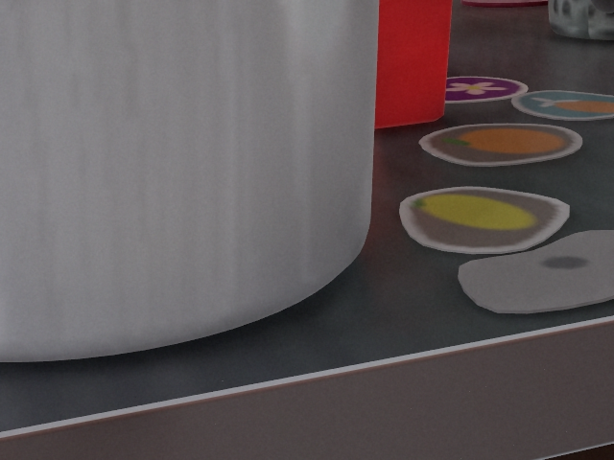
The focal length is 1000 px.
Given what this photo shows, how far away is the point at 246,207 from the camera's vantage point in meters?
0.201

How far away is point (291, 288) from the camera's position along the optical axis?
21.6cm

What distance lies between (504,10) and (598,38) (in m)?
0.197

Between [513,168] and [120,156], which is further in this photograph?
[513,168]

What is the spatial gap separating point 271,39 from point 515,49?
0.421 meters

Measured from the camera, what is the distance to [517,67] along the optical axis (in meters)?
0.527

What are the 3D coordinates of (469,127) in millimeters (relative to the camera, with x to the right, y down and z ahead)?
(63, -40, 387)

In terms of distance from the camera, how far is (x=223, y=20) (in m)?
0.185

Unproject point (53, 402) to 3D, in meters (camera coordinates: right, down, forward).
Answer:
(-0.048, 0.033, 0.189)

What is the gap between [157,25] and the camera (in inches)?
7.06

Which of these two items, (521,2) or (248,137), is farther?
(521,2)

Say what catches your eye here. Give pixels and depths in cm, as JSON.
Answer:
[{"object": "round sticker", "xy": [549, 105], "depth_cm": 42.0}, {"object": "rounded sticker", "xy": [442, 230], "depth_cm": 27.0}]

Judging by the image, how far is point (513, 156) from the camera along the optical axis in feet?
1.120

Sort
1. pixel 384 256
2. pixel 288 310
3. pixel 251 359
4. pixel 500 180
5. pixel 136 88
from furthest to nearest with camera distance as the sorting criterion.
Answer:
pixel 500 180, pixel 384 256, pixel 288 310, pixel 251 359, pixel 136 88

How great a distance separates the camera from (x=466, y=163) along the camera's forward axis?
336mm

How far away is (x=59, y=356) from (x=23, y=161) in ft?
0.138

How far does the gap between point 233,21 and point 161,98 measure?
0.065 ft

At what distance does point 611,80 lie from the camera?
479 mm
